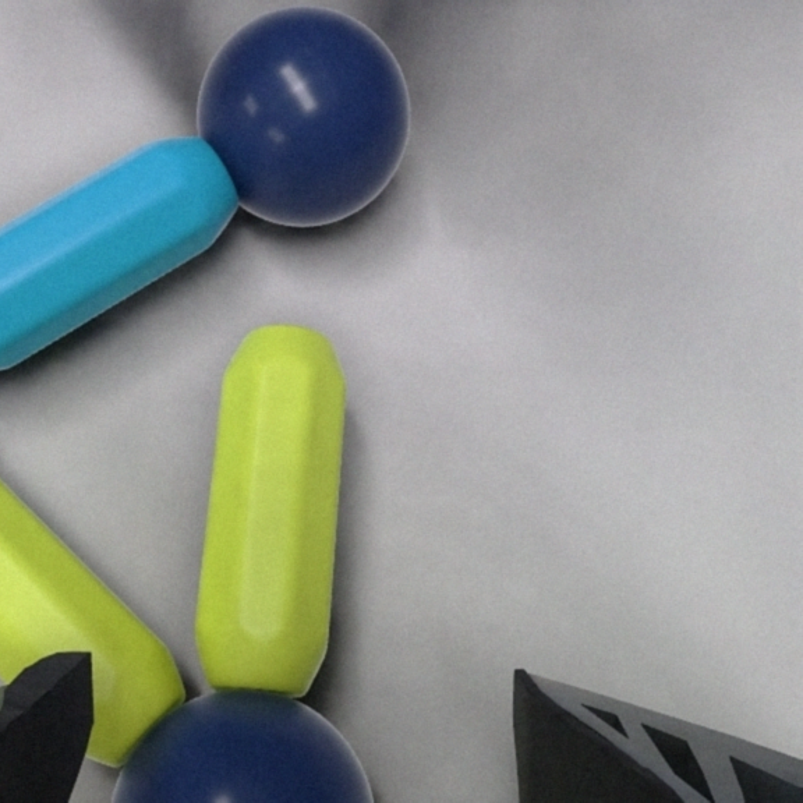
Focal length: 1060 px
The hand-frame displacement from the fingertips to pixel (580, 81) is 55 mm right, 75 mm up and 105 mm forward.
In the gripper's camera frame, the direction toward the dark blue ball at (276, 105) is up.
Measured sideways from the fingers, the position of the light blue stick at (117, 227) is 25 mm left.
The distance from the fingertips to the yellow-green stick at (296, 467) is 45 mm.
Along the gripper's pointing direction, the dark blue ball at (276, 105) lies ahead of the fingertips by 63 mm.
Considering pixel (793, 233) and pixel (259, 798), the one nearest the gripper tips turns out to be pixel (259, 798).
